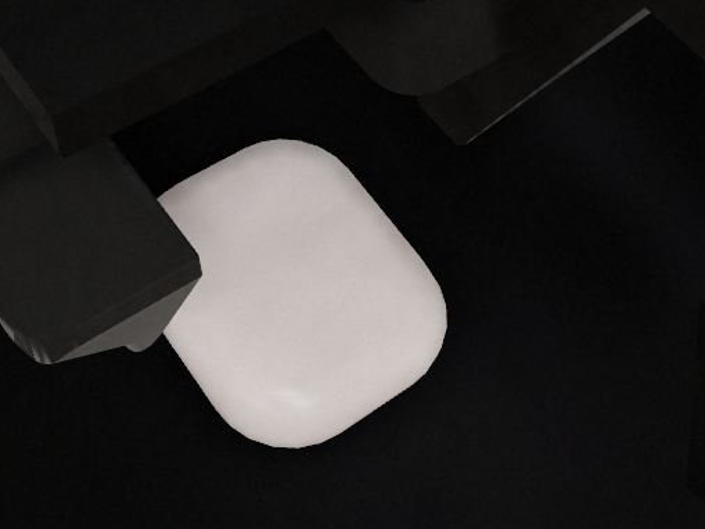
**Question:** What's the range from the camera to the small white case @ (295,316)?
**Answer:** 7.6 in

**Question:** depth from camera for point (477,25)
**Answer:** 4.5 in

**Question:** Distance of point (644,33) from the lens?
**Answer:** 10.4 in

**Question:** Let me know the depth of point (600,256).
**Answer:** 9.1 in

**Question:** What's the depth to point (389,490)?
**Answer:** 7.9 in

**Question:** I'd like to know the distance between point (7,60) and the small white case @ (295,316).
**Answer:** 4.6 in

